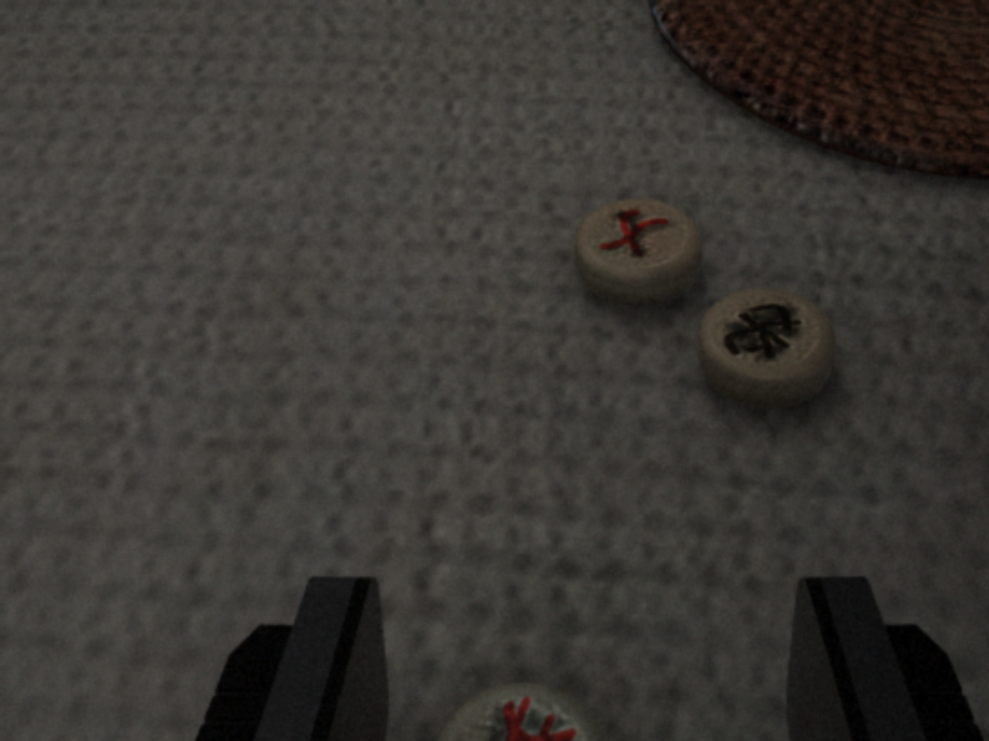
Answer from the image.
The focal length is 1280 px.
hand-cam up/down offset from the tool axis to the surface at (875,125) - 0.01 m up
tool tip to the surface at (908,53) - 0.22 m
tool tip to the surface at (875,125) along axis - 0.18 m
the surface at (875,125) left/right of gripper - right
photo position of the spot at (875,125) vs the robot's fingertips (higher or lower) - higher
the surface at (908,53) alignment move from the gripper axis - 0.08 m right; 0.02 m up
